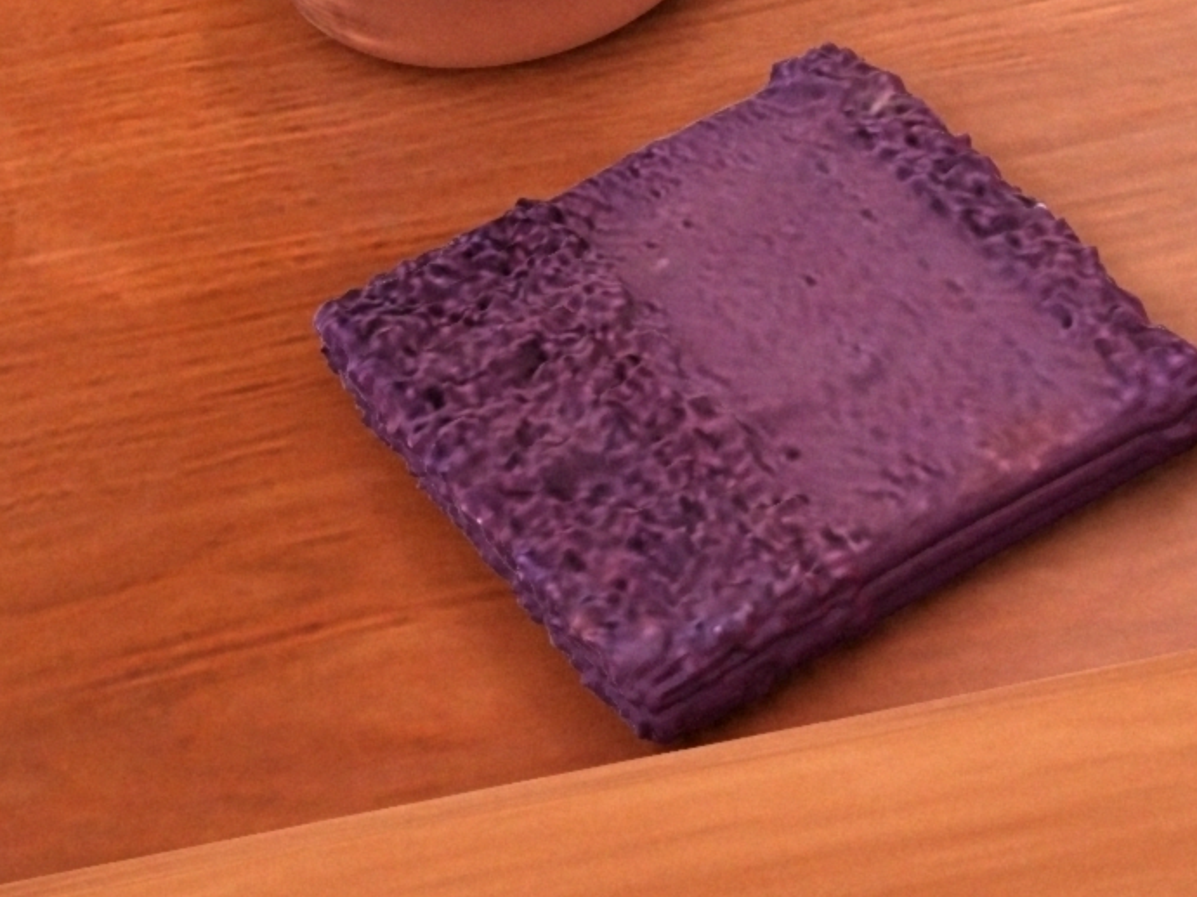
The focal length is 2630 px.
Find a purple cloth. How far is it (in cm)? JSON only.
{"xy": [748, 502], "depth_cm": 38.2}
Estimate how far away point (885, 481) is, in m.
0.383
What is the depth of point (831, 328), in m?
0.405
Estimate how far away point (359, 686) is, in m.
0.391
